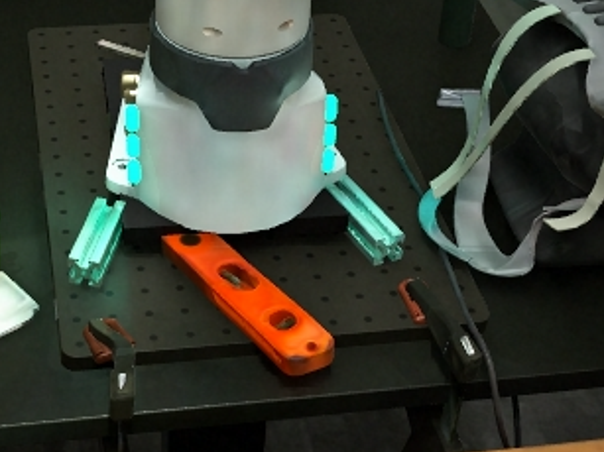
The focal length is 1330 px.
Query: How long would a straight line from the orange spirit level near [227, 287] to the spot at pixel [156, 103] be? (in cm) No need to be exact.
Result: 14
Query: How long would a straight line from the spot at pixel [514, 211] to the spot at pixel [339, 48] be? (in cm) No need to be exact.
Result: 29
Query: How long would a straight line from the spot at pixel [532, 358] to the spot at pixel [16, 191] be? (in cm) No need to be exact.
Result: 43
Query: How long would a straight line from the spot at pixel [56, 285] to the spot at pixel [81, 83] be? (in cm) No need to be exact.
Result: 28
